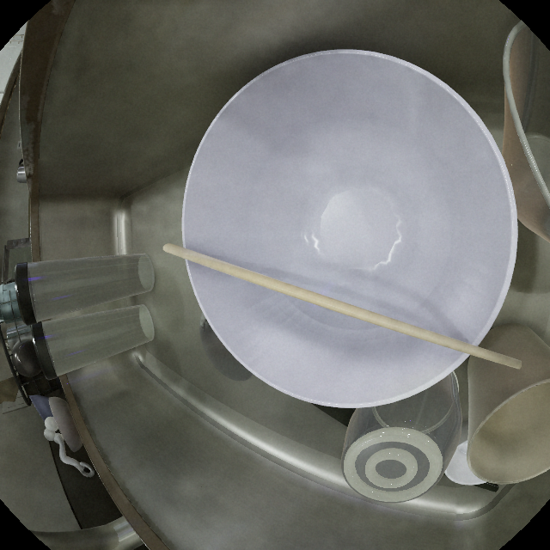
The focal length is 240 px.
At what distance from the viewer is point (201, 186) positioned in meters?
0.152

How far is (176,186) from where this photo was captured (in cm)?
31.6

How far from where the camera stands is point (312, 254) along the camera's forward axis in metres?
0.199

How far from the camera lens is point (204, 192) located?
0.511 feet

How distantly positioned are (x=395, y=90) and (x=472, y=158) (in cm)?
4.7

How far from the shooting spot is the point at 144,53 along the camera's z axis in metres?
0.078

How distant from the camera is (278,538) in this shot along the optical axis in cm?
14.8

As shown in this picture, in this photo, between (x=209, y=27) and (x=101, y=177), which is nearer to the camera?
(x=209, y=27)

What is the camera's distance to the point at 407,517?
0.144 metres

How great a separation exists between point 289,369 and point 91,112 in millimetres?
231

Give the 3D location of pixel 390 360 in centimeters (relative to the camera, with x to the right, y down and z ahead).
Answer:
(5.9, 4.4, 11.0)

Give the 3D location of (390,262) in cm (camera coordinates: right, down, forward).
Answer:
(8.4, -0.9, 16.4)

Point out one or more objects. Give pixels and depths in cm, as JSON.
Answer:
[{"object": "clear tall container", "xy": [52, 289], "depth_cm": 24.3}, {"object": "chopstick", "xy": [357, 314], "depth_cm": 8.8}]

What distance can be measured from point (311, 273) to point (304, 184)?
72 mm

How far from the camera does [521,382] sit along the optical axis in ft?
0.198

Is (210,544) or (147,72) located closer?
(147,72)

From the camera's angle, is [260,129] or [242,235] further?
[242,235]

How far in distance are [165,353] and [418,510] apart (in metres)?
0.477
